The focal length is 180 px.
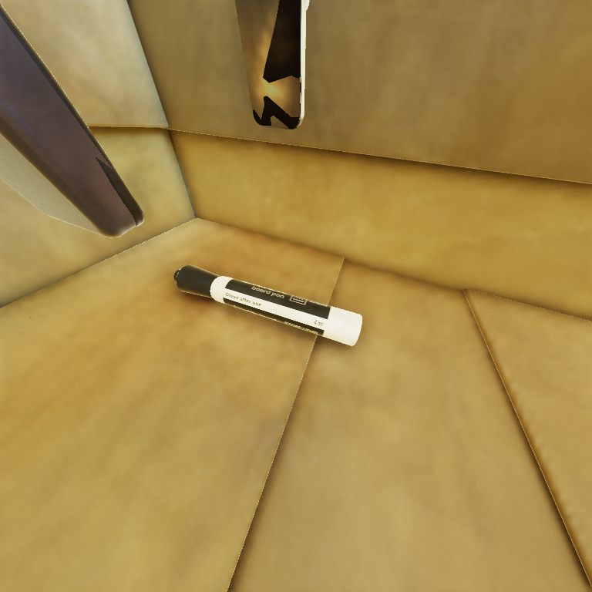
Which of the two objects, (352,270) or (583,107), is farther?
(352,270)

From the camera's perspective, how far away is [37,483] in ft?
0.19

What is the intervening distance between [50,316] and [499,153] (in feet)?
0.85

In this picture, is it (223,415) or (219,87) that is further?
(219,87)

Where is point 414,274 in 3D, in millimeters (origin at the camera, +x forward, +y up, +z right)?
(157, 19, 104)

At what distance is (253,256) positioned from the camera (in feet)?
0.53

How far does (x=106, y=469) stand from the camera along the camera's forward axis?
0.06 m

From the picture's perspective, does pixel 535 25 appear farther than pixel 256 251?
No

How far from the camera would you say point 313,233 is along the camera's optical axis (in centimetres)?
16.7

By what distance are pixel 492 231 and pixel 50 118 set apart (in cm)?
18.8

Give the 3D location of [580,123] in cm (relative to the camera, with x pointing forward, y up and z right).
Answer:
(7.9, 7.6, 12.5)

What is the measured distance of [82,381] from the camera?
3.14 inches

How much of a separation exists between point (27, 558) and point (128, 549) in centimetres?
2.6

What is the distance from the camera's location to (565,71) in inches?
2.88

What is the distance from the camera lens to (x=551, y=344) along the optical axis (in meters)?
0.11

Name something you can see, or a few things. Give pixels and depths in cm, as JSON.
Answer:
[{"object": "marker", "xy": [333, 321], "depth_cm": 9.6}]

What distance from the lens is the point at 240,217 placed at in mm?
187

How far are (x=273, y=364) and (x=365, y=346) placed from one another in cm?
5.6
